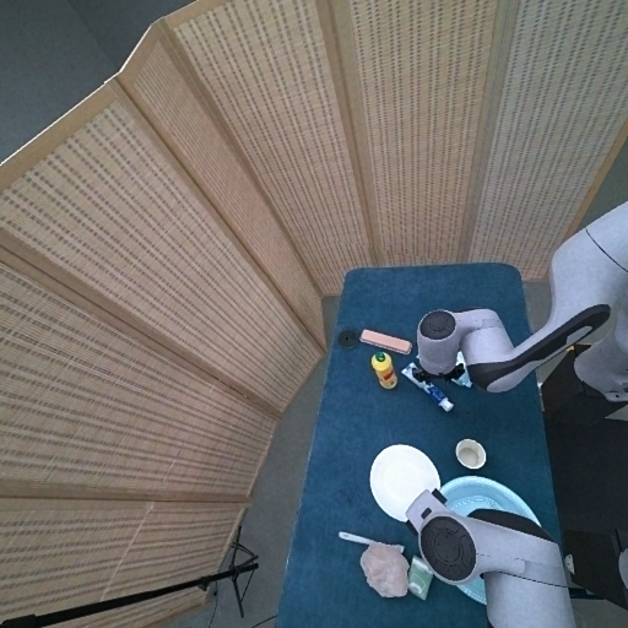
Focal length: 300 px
(1) Which object lies further away from the lens, the yellow bottle @ x=386, y=374 or the pink long case @ x=379, y=339? Reply in plain English.
Solution: The pink long case sits farther back.
(2) Not the pixel distance, the real one: how far is the pink long case @ x=379, y=339 from the spot at pixel x=573, y=313, in cm? Reply in plain English.
Solution: It's about 73.3 cm.
(3) Is the gap between the camera and the paper cup @ x=464, y=449 smaller than 50 cm? Reply YES or NO.
Solution: NO
(4) Depth of the spot at pixel x=386, y=379 from the viewer, in cm? Reply in plain English.
Solution: The spot at pixel x=386, y=379 sits about 101.7 cm away.
(5) Using depth, how far is the paper cup @ x=464, y=449 from the yellow bottle @ x=386, y=374, in cm? Reply in plain English.
Solution: Around 31.6 cm.
(6) Along the viewing direction, how far away is the spot at pixel x=573, y=313, in cm? Reply in plain English.
Solution: I'd estimate 48.0 cm.
(7) quick q: the spot at pixel x=566, y=331 farther from cam than the spot at pixel x=617, y=454? Reply YES or NO.
Solution: NO
